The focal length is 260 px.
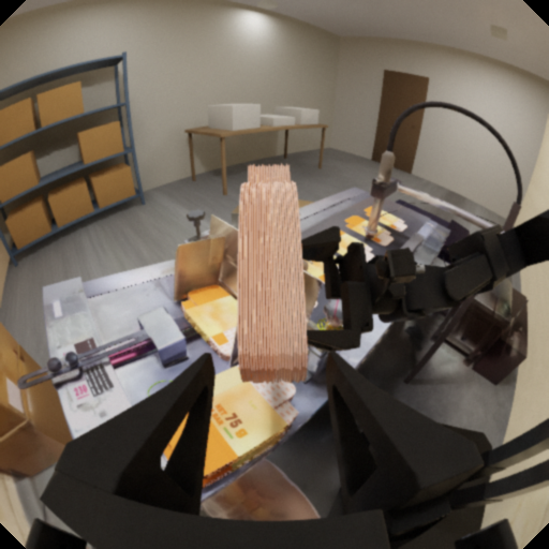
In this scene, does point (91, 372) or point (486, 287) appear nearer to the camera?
point (91, 372)

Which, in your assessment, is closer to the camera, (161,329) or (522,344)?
(161,329)

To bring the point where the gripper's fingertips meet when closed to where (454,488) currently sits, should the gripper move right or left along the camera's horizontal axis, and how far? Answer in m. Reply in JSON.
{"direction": "right", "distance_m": 0.049}

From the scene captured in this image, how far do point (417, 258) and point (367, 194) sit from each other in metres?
0.539

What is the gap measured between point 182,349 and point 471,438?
3.802 ft

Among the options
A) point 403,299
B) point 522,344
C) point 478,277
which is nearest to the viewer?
point 403,299

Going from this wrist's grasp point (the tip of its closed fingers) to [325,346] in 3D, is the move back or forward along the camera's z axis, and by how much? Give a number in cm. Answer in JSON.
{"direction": "forward", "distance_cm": 17.0}

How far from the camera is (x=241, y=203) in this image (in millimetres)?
100

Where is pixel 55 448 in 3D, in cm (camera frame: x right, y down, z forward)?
(-99.9, 79.4, 65.2)

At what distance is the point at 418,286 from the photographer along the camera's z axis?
27.8cm

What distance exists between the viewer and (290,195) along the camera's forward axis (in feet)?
0.336

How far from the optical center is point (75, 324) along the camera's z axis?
0.378m

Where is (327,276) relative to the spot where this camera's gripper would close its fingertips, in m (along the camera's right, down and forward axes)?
(0.069, -0.038, 0.207)

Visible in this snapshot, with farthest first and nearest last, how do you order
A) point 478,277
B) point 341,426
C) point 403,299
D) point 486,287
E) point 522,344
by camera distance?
point 522,344 > point 486,287 > point 478,277 > point 403,299 > point 341,426

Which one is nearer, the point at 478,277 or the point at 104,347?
the point at 478,277

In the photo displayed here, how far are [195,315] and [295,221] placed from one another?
1.431ft

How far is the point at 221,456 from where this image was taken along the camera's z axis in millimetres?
243

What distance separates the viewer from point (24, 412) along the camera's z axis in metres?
0.550

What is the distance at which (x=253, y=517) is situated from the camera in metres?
0.421

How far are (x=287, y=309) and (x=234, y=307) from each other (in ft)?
1.541

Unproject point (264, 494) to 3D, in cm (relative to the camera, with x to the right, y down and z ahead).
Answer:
(-2.6, 55.9, 47.7)

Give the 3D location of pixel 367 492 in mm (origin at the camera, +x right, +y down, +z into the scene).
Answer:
(27, 65, 52)

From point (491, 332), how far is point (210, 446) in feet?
4.898

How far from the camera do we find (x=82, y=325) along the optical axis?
382mm

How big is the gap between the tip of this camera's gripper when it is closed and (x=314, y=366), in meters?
0.342

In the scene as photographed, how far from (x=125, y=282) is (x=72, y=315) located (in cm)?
17.6

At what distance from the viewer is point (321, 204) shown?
1042mm
